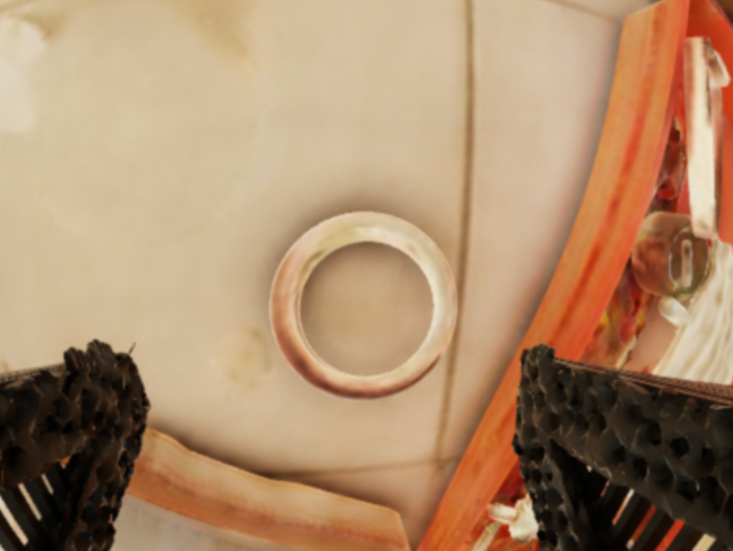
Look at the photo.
**distance camera the mottled tape ring near (x=304, y=361)**
I'd estimate 120 mm.

**Tell me the distance between the camera and pixel (x=627, y=279).**
Its depth is about 153 mm.

**Find the distance between pixel (x=473, y=285) and the camera.**
I'd estimate 155 mm.

